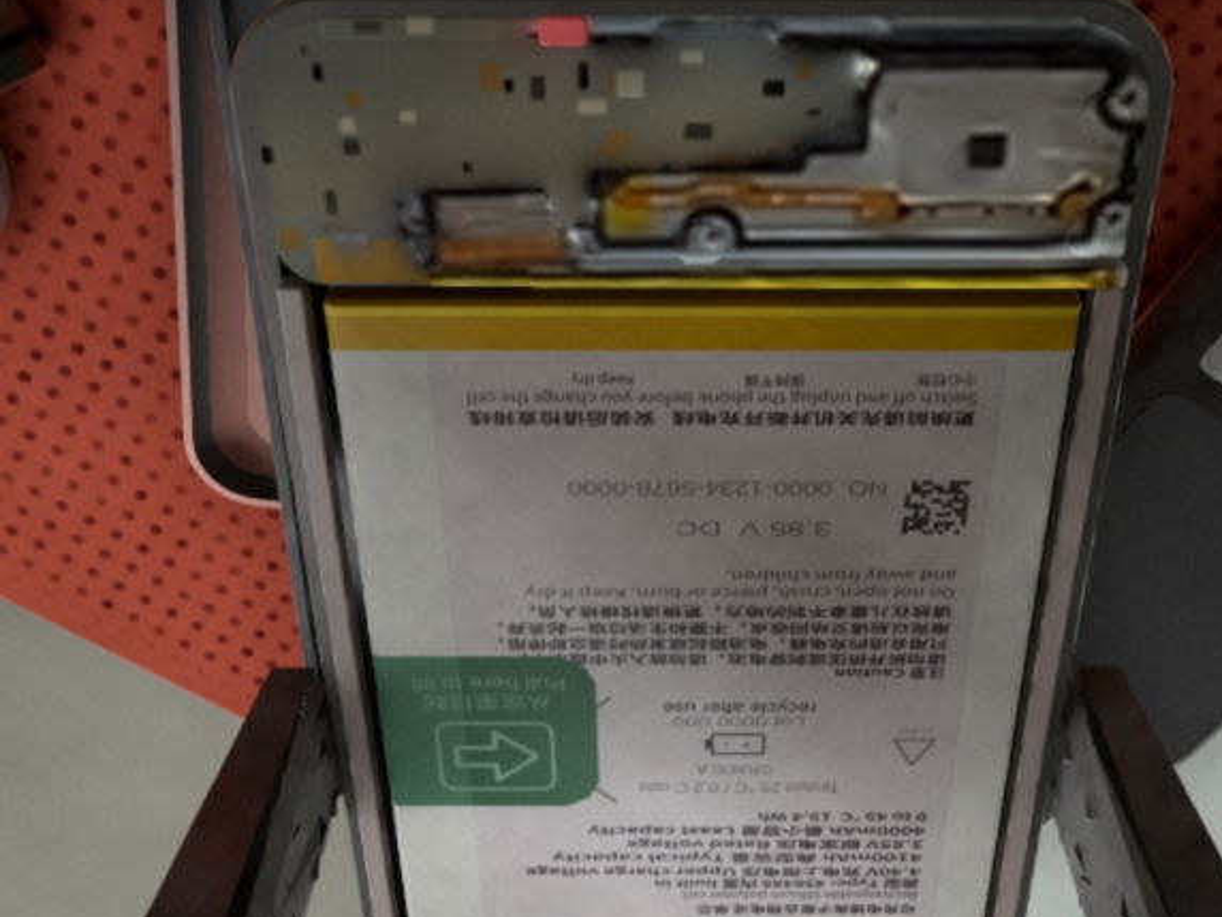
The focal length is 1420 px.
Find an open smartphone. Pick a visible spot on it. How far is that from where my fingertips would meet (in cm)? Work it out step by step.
Where the fingertips would meet: at (695, 730), depth ≈ 15.3 cm
Open smartphone: at (804, 514), depth ≈ 13.1 cm
Forward = object depth - fingertip depth = 13.1 - 15.3 = -2.2 cm
Right of the fingertips ≈ 1.0 cm
Down from the fingertips ≈ -2.4 cm
Straight-line distance = √(forward² + right² + down²) = √((-2.2)² + 1.0² + (-2.4)²) = 3.4 cm
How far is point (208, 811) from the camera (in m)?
0.132
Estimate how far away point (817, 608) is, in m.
0.136
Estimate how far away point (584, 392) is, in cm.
12.4
